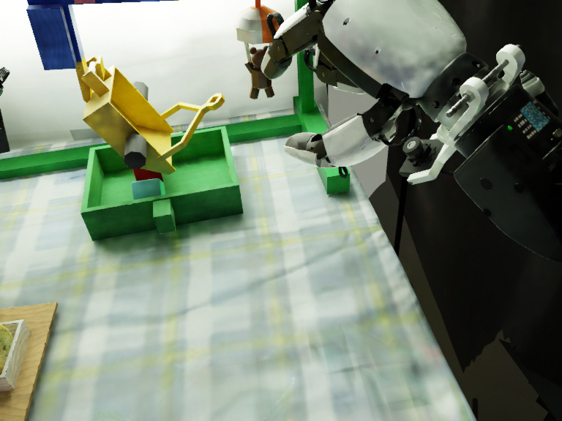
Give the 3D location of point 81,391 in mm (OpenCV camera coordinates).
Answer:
(-154, 140, 391)

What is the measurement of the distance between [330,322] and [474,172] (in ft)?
0.572

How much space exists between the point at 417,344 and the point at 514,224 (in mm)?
135

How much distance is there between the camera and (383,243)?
19.25 inches

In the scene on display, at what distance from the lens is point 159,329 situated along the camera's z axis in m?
0.430

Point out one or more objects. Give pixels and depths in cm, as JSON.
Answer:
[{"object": "yellow container", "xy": [113, 112], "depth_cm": 45.6}]

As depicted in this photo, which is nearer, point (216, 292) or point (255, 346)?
point (255, 346)

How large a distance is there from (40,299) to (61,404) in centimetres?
11.7

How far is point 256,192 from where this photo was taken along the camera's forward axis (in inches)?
22.06

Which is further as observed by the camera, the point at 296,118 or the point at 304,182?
the point at 296,118

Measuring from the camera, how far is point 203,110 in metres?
0.510

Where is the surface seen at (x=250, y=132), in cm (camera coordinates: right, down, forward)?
(-3.8, -9.7, 63.0)

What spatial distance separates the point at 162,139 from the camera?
550mm

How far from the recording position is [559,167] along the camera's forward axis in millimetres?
326

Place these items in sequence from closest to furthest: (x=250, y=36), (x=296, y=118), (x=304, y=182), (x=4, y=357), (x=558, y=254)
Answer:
1. (x=558, y=254)
2. (x=4, y=357)
3. (x=250, y=36)
4. (x=304, y=182)
5. (x=296, y=118)

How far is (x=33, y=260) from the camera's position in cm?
50.3

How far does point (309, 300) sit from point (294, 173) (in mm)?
184

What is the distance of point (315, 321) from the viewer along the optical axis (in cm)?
42.6
